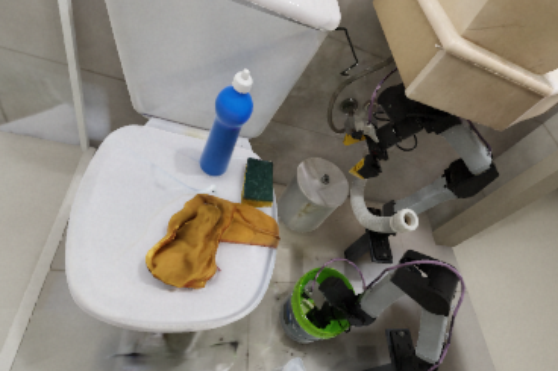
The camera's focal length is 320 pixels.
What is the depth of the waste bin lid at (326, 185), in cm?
114.5
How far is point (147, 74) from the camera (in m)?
0.652
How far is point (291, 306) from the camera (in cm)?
94.0
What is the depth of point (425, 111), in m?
0.743
